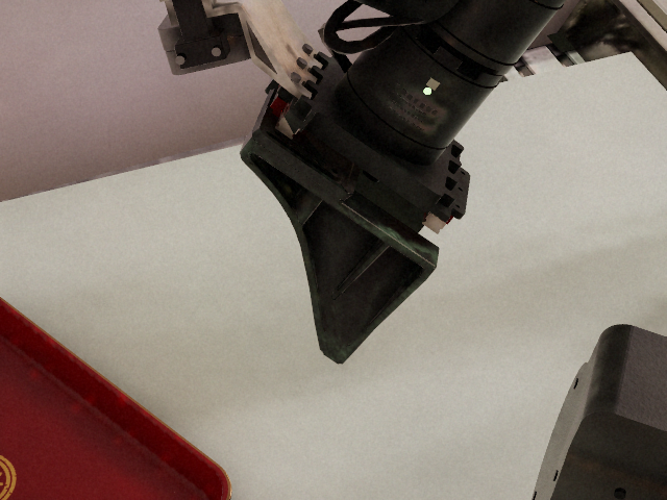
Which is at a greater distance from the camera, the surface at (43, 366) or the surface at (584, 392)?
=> From the camera's viewpoint, the farther of the surface at (43, 366) and the surface at (584, 392) is the surface at (43, 366).
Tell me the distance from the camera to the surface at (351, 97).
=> The range from the camera to the surface at (351, 97) is 0.846 m.
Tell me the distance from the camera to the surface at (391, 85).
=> The image puts the surface at (391, 85) at a depth of 0.833 m.
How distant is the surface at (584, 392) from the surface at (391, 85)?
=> The 3D distance between the surface at (391, 85) and the surface at (584, 392) comes to 0.311 m.
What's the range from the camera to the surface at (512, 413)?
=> From where the picture was taken, the surface at (512, 413) is about 1.006 m away.
